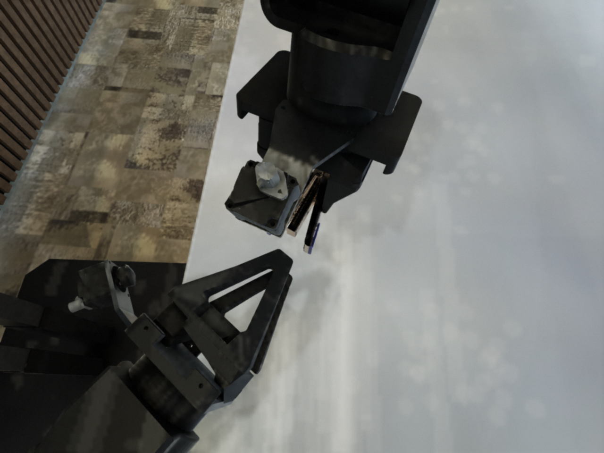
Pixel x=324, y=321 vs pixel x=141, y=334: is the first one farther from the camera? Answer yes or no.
yes

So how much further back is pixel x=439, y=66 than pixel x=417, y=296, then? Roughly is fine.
0.17 m

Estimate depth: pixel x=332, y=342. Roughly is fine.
0.38 m

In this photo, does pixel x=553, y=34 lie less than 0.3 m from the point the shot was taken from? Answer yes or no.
no

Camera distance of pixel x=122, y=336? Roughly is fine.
1.11 m

